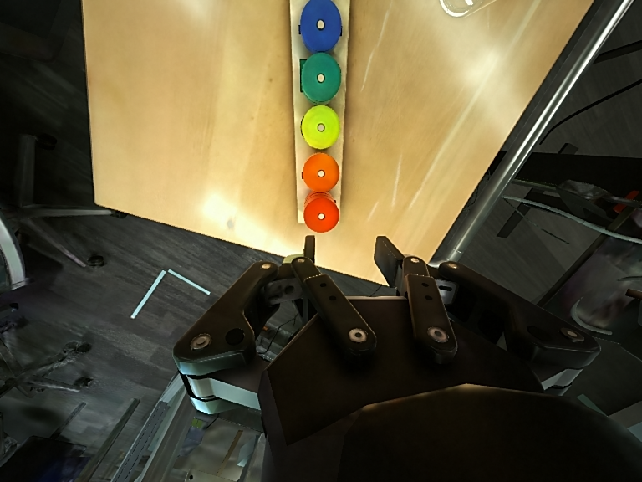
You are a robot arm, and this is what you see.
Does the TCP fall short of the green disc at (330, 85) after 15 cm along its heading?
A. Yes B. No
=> B. No
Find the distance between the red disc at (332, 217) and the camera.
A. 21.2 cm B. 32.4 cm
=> A. 21.2 cm
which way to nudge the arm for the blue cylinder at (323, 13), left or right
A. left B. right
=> A. left
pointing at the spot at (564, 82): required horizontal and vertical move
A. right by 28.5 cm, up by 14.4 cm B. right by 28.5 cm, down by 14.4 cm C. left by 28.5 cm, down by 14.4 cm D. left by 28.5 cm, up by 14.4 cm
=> A. right by 28.5 cm, up by 14.4 cm
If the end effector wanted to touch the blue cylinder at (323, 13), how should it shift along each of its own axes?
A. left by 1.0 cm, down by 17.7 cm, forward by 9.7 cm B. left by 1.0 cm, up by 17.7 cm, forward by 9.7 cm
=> B. left by 1.0 cm, up by 17.7 cm, forward by 9.7 cm
